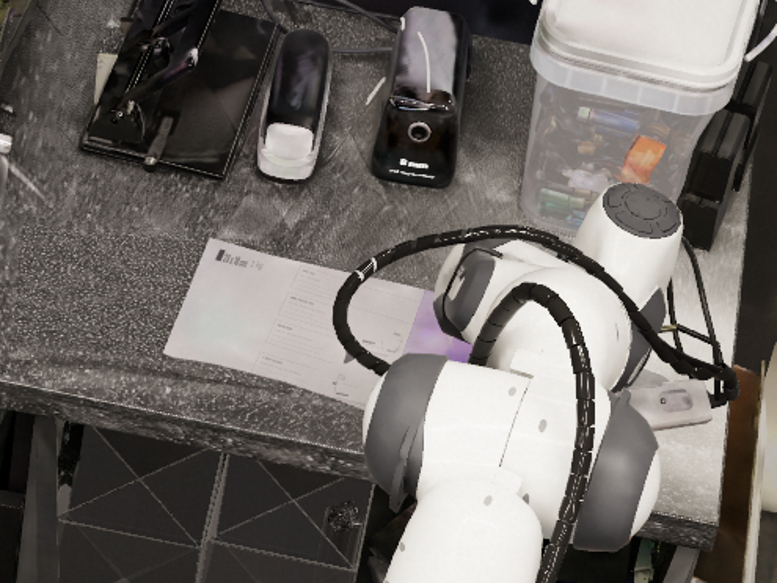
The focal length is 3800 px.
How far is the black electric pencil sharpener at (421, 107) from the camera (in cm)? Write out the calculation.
Physical size ≈ 18.3 cm
Opposite edges: (409, 185), (438, 11)
Size in the image = √((438 - 409)² + (185 - 11)²) = 176 px
Depth = focal length × physical size / size in the image = 3800 × 18.3 / 176 = 395.1 cm
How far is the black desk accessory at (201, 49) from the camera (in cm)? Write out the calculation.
Physical size ≈ 15.7 cm
Opposite edges: (121, 21), (265, 73)
Size in the image = √((265 - 121)² + (73 - 21)²) = 153 px
Depth = focal length × physical size / size in the image = 3800 × 15.7 / 153 = 389.9 cm
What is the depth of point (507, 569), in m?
2.661
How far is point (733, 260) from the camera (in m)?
3.692
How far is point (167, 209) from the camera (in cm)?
366.3
